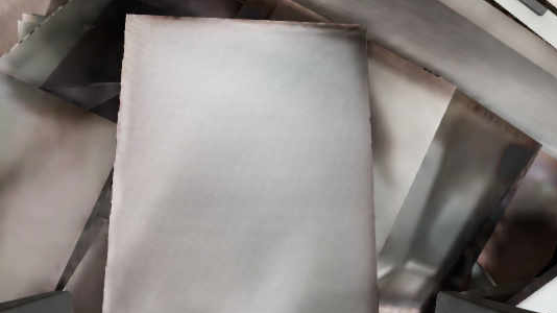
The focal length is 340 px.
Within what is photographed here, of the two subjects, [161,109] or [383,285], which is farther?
[383,285]

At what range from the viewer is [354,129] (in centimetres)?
8.5

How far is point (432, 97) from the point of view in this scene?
3.64 inches

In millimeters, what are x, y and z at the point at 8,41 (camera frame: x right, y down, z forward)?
(-84, -36, 105)

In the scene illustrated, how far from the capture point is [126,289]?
0.239 ft

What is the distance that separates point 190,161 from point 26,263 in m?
0.046

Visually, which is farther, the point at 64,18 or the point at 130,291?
the point at 64,18

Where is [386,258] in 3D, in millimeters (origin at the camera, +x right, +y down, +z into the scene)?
(34, 32, 109)

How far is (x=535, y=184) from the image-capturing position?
0.447 ft

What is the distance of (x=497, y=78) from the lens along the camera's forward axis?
0.072 m

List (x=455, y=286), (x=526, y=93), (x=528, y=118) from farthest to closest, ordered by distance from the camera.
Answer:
(x=455, y=286), (x=528, y=118), (x=526, y=93)

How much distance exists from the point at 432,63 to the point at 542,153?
0.077 m

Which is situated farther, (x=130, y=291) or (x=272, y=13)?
(x=272, y=13)

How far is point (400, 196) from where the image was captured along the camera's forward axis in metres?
0.087

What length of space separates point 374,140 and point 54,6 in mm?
101

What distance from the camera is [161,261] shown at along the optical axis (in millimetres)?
75

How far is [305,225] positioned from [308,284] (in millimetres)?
13

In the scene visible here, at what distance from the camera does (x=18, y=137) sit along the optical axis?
0.085 metres

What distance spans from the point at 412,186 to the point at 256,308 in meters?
0.060

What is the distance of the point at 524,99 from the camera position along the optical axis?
77 millimetres

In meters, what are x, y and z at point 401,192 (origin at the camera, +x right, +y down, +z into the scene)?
(0.030, 0.009, 0.087)

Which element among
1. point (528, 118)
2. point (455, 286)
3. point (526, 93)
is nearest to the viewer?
point (526, 93)
